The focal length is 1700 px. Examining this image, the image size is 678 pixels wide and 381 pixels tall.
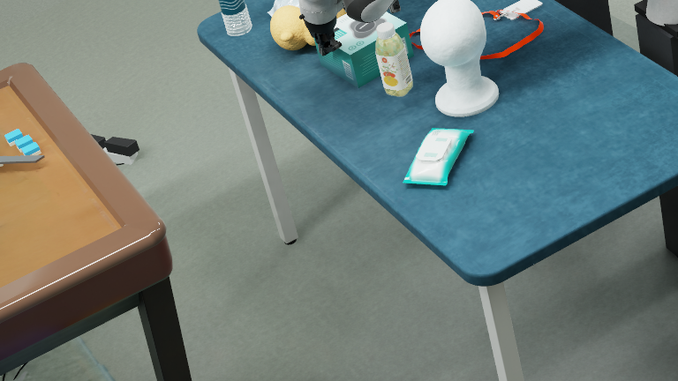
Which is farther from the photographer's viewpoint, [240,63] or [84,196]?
[240,63]

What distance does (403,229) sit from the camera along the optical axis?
185.10 inches

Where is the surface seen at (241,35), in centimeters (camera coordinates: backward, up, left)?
(-429.7, 39.3, 24.7)

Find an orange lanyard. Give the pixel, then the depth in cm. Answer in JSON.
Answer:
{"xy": [497, 55], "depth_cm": 395.8}

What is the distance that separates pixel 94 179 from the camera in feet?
12.60

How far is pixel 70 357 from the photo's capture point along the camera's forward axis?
457.4 centimetres

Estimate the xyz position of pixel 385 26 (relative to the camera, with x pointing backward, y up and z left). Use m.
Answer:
(-3.839, 0.373, -0.105)

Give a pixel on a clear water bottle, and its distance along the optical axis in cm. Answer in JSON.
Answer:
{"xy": [237, 9], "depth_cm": 425.0}

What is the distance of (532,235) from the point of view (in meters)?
3.42

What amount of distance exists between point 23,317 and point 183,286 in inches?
46.00

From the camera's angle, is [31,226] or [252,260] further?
[252,260]

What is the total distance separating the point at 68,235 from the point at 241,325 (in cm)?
91.8

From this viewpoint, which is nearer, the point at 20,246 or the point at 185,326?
the point at 20,246

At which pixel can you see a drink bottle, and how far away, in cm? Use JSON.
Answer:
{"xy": [389, 55], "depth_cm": 384.5}

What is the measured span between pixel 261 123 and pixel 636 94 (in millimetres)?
1173

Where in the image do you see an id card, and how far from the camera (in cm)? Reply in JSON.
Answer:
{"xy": [521, 8], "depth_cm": 410.0}

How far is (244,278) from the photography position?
15.363 feet

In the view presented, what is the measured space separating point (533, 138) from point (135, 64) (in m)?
2.36

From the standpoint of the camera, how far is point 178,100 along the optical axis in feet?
18.02

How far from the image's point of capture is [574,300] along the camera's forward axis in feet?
14.16

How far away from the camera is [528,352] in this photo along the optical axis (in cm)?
420.2
